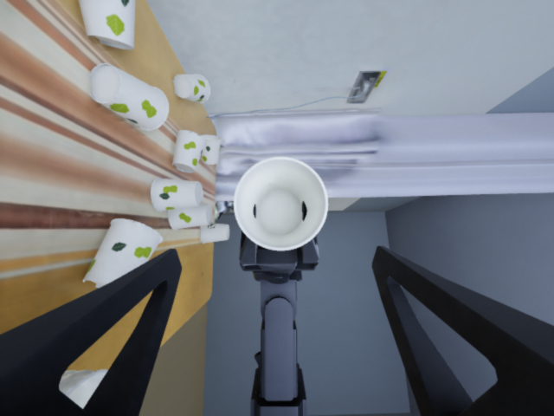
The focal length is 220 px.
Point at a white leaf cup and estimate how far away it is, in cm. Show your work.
Pixel: (151, 117)
Edges: (117, 113), (138, 79)
Apparent size = √((138 − 117)² + (113 − 79)²) = 40 px
True size ≈ 5.7 cm
Distance from the camera = focal length × true size ÷ apparent size = 220 × 5.7 ÷ 40 = 31.4 cm
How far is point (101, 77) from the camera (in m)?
0.29
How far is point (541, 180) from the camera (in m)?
0.91
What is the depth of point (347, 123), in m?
0.93
